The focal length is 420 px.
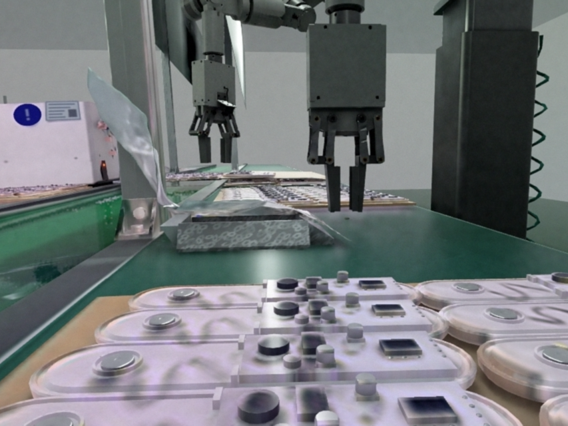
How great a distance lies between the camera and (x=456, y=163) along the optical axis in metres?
0.755

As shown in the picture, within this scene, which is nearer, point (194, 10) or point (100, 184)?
point (194, 10)

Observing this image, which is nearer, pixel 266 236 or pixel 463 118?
pixel 266 236

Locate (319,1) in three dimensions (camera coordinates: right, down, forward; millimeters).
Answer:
(98, -586, 1156)

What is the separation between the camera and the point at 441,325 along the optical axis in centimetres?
16.9

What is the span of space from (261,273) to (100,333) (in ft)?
0.448

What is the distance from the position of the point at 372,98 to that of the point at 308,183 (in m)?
0.660

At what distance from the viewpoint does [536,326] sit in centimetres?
16.3

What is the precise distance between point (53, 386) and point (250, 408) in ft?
0.216

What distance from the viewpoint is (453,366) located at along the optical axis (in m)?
0.129

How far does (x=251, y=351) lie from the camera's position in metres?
0.142

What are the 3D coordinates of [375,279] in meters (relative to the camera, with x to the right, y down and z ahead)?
(0.049, 0.036, 0.221)

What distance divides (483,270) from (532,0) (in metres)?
0.664

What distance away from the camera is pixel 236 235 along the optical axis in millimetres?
368

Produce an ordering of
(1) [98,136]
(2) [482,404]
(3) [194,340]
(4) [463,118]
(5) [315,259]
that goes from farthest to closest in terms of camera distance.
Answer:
(1) [98,136] > (4) [463,118] > (5) [315,259] > (3) [194,340] > (2) [482,404]

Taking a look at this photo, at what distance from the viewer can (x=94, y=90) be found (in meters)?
0.388

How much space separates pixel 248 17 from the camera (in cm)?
98.9
